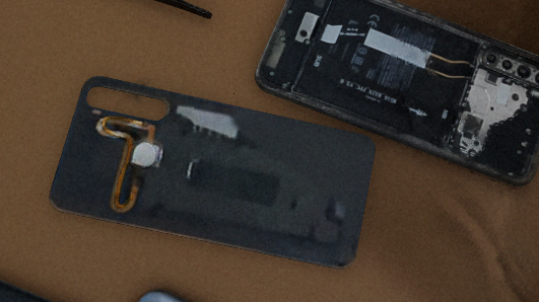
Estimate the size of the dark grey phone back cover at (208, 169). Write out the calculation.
Actual size ~ 15.4 cm
Endpoints: (65, 140), (365, 202)
Size in pixels = sqrt((365 - 65)**2 + (202 - 140)**2) = 306 px
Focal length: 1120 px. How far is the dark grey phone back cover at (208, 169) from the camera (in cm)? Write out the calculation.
Depth = focal length * actual size / size in pixels = 1120 * 15.4 / 306 = 56.4 cm
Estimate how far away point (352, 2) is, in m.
0.620
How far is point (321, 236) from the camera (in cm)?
57.2
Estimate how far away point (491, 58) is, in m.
0.624
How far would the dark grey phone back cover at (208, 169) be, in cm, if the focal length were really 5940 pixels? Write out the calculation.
Depth = focal length * actual size / size in pixels = 5940 * 15.4 / 306 = 298.9 cm
